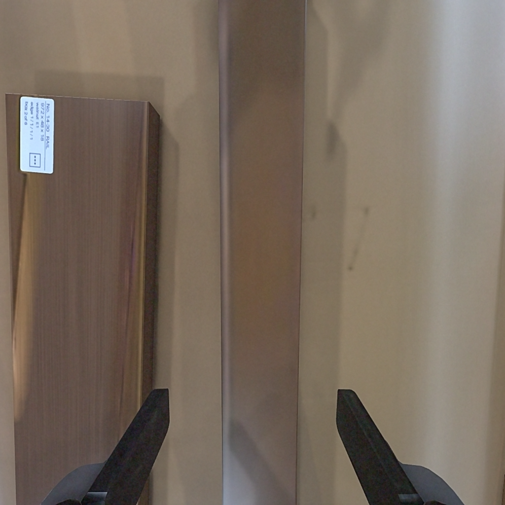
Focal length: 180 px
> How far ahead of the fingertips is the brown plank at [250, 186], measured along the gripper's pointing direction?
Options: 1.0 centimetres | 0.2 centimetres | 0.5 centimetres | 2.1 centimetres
2.1 centimetres
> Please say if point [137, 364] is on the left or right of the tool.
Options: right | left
left
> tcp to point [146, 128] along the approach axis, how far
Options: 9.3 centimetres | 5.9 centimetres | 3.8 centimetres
5.9 centimetres
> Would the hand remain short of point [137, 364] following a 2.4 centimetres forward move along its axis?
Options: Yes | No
Yes
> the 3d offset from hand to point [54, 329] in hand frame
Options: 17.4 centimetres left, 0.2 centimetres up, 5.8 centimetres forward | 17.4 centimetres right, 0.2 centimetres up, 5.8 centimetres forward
17.4 centimetres left, 0.2 centimetres up, 5.8 centimetres forward
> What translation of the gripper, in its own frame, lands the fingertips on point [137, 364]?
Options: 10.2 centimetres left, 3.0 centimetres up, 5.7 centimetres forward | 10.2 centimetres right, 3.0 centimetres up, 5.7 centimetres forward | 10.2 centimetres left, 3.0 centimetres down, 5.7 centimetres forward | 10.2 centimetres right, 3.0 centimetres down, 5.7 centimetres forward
10.2 centimetres left, 3.0 centimetres down, 5.7 centimetres forward
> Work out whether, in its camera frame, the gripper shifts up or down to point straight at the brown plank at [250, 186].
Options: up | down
up
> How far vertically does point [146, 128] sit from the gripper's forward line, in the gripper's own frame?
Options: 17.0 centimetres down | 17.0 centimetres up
17.0 centimetres up
